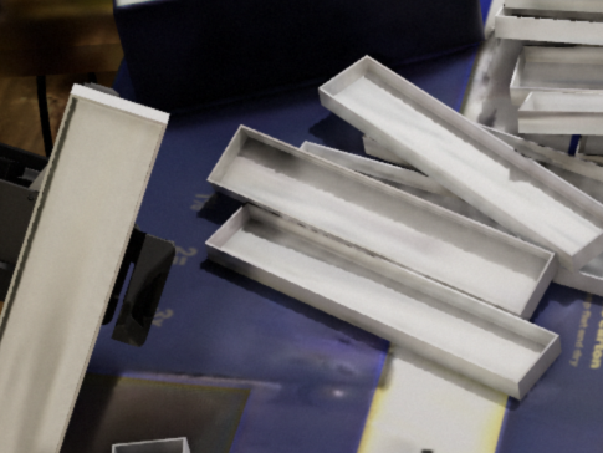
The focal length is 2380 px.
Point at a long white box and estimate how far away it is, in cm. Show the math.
Location: (59, 300)
Endpoints: (7, 294), (100, 324)
Apparent size = √((100 - 7)² + (324 - 294)²) = 98 px
True size ≈ 5.4 cm
Depth = focal length · true size / apparent size = 2380 · 5.4 / 98 = 131.1 cm
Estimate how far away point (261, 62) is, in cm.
202.3
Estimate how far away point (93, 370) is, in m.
1.821
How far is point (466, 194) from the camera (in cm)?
186.4
